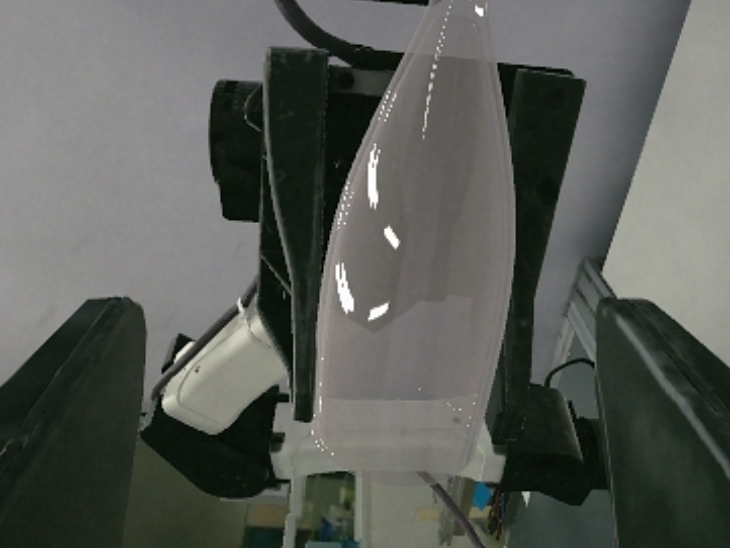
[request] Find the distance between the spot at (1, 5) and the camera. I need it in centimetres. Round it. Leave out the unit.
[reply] 61
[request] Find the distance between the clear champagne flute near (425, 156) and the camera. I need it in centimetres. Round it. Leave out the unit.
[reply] 14
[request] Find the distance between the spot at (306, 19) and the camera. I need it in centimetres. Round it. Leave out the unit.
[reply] 22
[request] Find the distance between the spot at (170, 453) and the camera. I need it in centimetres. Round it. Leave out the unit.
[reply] 46
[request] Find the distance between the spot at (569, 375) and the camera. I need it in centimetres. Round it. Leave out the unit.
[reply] 79
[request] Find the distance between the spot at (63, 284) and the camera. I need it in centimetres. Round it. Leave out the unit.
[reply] 79
